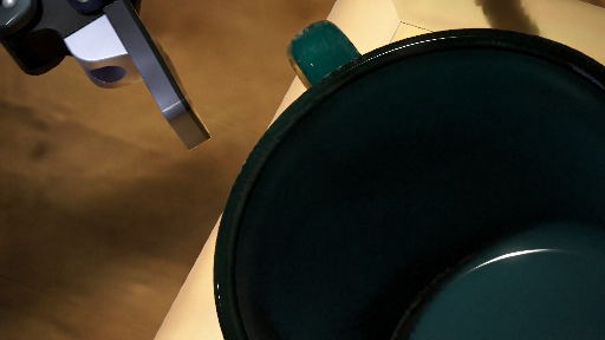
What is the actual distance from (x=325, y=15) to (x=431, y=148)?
1.05m

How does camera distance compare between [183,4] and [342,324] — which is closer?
[342,324]

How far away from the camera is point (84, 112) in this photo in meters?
1.65

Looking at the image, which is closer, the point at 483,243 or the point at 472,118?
the point at 472,118

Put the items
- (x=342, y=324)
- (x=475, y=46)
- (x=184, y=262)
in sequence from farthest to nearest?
1. (x=184, y=262)
2. (x=342, y=324)
3. (x=475, y=46)

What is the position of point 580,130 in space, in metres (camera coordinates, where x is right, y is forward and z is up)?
(0.063, 0.558, 0.009)

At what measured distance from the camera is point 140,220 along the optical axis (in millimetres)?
1597

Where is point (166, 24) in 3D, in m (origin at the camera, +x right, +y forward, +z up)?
(-0.092, 1.662, 0.099)

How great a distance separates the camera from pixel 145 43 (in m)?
0.60

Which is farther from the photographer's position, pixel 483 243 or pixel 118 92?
pixel 118 92

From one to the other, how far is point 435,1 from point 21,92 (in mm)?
1031

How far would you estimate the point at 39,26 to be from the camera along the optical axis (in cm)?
61.9

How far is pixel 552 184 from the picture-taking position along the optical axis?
23.43 inches

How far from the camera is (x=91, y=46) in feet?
2.01

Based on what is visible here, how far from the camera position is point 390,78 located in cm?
55.7

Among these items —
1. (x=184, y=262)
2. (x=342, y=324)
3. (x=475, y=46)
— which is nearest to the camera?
(x=475, y=46)

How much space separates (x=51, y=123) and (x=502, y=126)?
43.41 inches

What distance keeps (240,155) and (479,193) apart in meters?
1.00

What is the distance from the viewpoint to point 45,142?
1648 millimetres

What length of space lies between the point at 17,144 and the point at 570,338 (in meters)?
1.08

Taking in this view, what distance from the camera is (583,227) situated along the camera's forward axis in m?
0.61

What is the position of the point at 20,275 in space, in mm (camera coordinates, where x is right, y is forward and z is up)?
(-184, 1606, -69)

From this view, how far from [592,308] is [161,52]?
124mm
